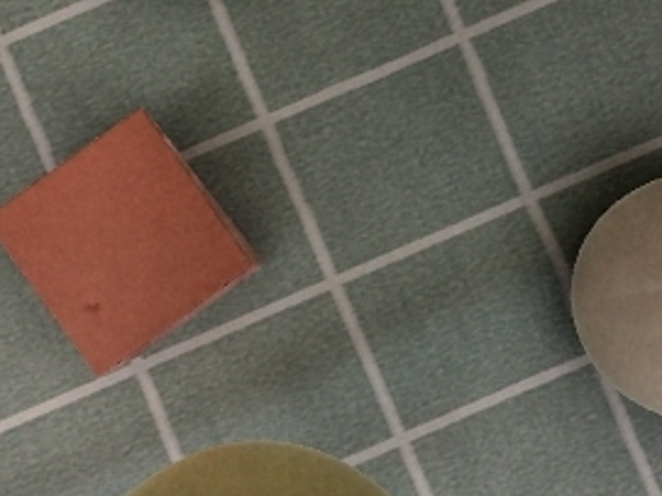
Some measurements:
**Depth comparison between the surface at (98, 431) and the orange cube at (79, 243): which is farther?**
The surface at (98, 431) is further.

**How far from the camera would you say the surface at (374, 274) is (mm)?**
Looks like 176 millimetres.

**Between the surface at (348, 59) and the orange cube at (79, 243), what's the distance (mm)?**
Estimated: 74 millimetres.

